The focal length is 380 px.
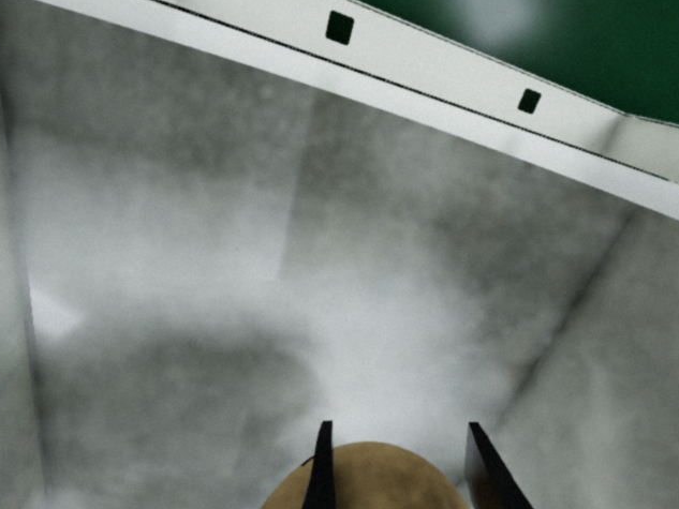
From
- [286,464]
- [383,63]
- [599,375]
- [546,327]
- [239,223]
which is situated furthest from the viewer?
[286,464]

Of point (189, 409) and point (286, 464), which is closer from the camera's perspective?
point (189, 409)

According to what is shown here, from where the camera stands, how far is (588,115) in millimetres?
153

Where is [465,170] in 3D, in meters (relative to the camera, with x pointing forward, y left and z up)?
(0.164, -0.056, 0.036)

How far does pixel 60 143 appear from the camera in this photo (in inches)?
5.49

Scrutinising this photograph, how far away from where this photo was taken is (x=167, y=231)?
0.521 ft

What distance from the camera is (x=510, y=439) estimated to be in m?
0.24

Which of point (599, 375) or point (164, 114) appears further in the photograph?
point (599, 375)

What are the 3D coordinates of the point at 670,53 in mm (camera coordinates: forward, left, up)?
(159, -147, 89)

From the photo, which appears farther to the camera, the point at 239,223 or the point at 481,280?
the point at 481,280

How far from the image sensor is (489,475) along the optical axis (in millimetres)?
93

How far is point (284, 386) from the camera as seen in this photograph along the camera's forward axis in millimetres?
208

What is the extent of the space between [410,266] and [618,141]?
105 millimetres

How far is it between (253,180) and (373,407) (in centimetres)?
15.3

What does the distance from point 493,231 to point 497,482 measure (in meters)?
0.12

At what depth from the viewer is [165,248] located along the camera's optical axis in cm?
16.2

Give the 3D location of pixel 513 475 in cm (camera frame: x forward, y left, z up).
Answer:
(23.7, -11.6, -14.7)

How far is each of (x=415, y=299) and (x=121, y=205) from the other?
133 millimetres

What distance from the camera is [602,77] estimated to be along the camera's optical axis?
0.525 ft

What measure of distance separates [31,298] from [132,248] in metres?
0.04

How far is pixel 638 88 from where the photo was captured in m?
0.16

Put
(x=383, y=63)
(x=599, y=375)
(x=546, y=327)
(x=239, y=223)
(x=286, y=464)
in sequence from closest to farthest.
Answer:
(x=383, y=63)
(x=239, y=223)
(x=599, y=375)
(x=546, y=327)
(x=286, y=464)

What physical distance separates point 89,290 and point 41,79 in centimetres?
7.8
